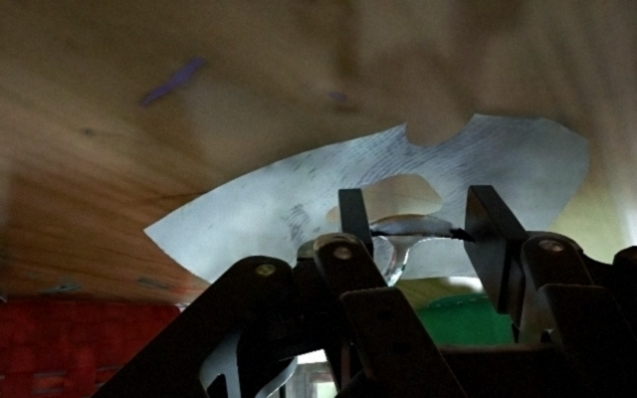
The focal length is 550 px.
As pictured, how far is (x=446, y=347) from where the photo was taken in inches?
3.85

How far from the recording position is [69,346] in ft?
1.06

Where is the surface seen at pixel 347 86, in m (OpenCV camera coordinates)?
(0.007, -0.028, 0.135)

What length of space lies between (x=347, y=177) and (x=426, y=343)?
0.10m

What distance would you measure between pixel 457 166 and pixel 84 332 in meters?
0.26

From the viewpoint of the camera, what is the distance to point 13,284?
0.986ft

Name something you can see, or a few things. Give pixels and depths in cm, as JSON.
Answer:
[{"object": "steel spoon", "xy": [387, 228], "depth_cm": 15.2}]

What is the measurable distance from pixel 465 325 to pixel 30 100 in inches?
12.04

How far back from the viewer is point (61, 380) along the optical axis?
0.31m

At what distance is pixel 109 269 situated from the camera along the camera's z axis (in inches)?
10.95

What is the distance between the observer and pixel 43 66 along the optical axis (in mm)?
125

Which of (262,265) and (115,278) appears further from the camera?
(115,278)

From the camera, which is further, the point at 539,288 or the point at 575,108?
the point at 575,108

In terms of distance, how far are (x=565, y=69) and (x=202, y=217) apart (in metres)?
0.10

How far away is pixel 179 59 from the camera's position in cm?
12.4

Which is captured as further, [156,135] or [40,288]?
[40,288]

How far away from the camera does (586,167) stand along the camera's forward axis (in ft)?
0.53

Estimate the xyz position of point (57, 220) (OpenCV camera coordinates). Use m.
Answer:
(-0.102, 0.008, 0.214)
